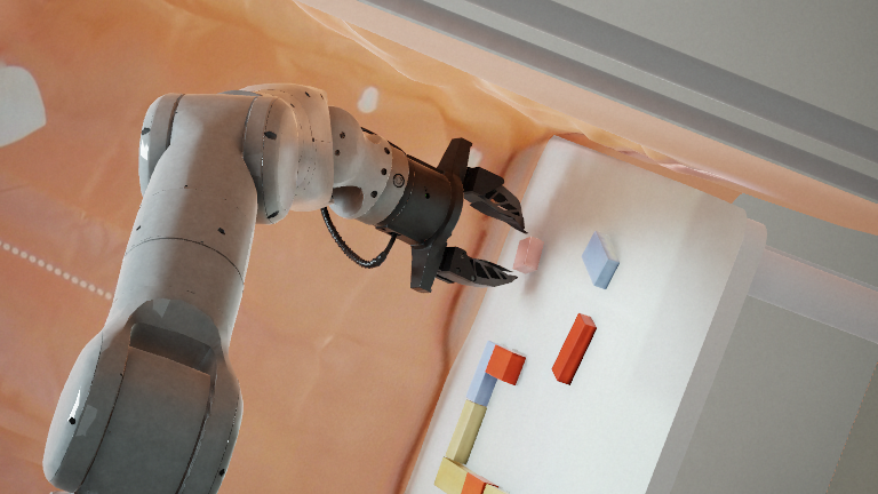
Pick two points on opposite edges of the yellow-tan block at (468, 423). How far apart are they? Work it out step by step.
Real size ≈ 5.7 cm
Edge pixels: (455, 460), (476, 403)
Apparent size = √((476 - 455)² + (460 - 403)²) = 61 px
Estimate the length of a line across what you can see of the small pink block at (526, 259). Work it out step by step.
Real size ≈ 3.8 cm
Edge pixels: (523, 273), (532, 236)
Apparent size = √((532 - 523)² + (273 - 236)²) = 38 px
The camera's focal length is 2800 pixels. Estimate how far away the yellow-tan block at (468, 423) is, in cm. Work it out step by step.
Depth = focal length × real size / apparent size = 2800 × 5.7 / 61 = 261.6 cm
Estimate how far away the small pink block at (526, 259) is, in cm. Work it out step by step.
Depth = focal length × real size / apparent size = 2800 × 3.8 / 38 = 280.0 cm
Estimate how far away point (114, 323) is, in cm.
201.4
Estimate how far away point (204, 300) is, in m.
2.044
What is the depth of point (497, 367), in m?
2.600
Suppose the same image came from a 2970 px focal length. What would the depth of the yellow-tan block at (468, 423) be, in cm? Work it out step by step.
Depth = focal length × real size / apparent size = 2970 × 5.7 / 61 = 277.5 cm
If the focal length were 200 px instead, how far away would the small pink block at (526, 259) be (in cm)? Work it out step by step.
Depth = focal length × real size / apparent size = 200 × 3.8 / 38 = 20.0 cm
